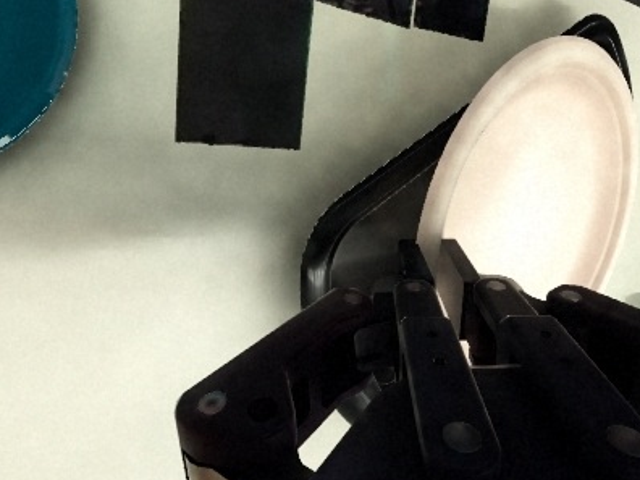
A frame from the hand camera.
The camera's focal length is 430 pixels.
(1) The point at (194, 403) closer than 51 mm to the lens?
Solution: no
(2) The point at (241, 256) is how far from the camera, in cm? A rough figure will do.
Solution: 18 cm
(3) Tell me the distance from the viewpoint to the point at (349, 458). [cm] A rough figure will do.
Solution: 8 cm
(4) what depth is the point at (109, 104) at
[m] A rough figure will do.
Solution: 0.14 m
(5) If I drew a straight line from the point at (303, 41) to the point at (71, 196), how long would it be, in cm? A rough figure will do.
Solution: 10 cm
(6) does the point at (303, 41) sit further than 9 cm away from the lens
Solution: yes
